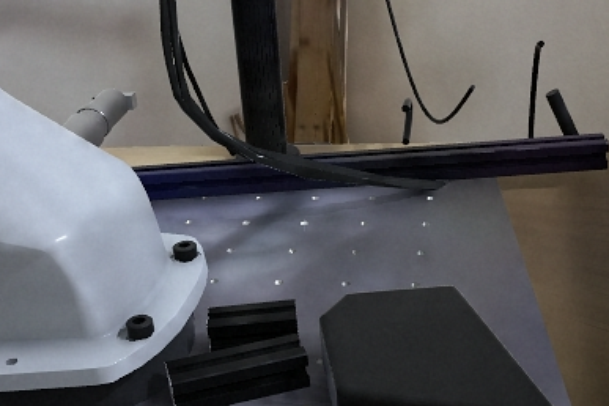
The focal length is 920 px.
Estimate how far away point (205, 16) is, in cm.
135.1
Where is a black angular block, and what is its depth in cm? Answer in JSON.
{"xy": [370, 370], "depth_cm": 40.1}
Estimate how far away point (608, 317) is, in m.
0.498
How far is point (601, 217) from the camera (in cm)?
60.3
